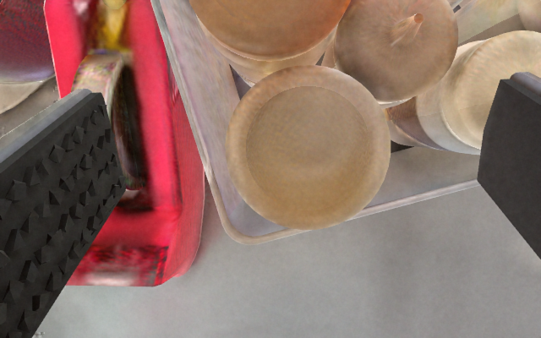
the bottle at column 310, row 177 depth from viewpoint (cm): 15.3
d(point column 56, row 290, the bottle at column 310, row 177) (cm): 10.0
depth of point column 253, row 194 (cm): 15.6
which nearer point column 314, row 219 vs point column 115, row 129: point column 314, row 219
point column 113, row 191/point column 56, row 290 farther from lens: point column 113, row 191
